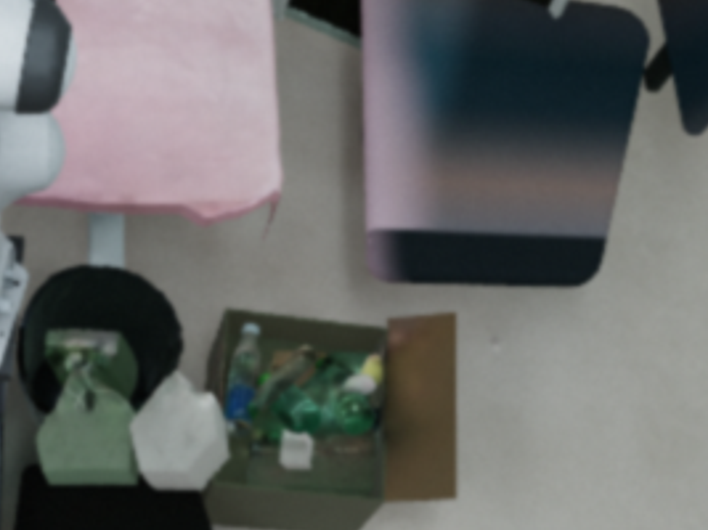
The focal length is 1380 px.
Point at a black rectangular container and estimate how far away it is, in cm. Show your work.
Location: (104, 502)
Opposite edges: (21, 478), (206, 483)
Size in pixels = √((206 − 21)² + (483 − 478)²) = 185 px
Actual size ≈ 30.5 cm
Depth = focal length × actual size ÷ size in pixels = 1380 × 30.5 ÷ 185 = 227.5 cm
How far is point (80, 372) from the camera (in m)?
2.233
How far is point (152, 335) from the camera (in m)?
2.513
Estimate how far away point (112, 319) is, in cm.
255.0
